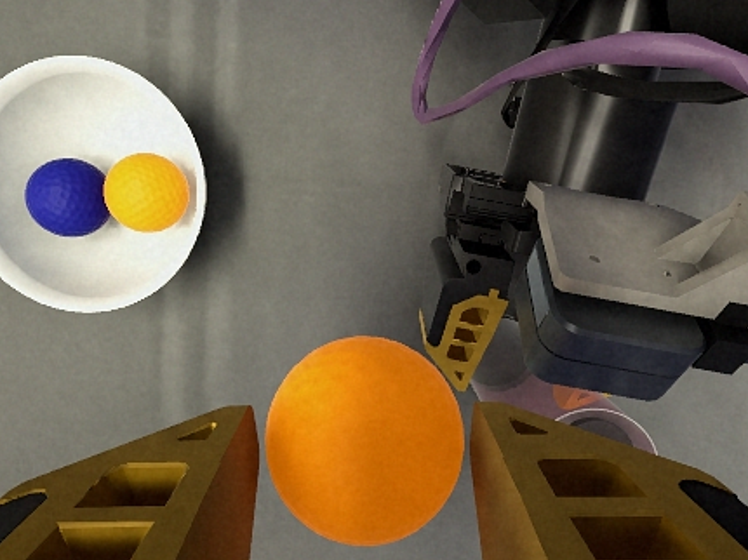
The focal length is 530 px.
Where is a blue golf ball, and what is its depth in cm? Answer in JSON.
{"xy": [77, 186], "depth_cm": 24.5}
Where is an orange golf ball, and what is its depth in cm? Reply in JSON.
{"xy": [348, 407], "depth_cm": 8.8}
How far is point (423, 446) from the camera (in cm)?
8.8
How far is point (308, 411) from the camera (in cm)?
9.0
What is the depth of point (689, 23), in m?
0.155
